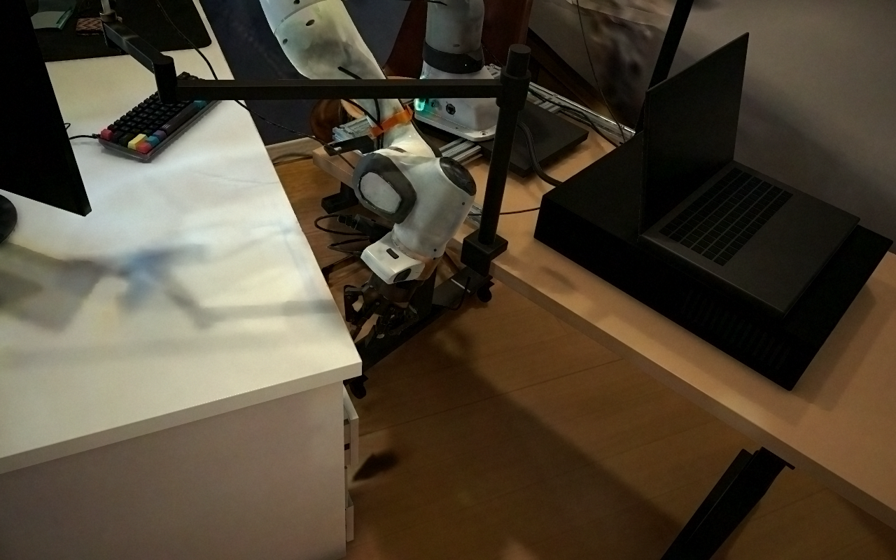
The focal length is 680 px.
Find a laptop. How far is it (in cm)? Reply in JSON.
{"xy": [722, 227], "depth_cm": 110.0}
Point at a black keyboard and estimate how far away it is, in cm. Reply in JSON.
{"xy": [157, 130], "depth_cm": 132.8}
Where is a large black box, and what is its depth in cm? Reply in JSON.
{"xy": [582, 205], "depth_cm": 114.5}
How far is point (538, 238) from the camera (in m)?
1.211
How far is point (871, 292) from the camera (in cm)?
119.2
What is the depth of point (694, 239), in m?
1.071
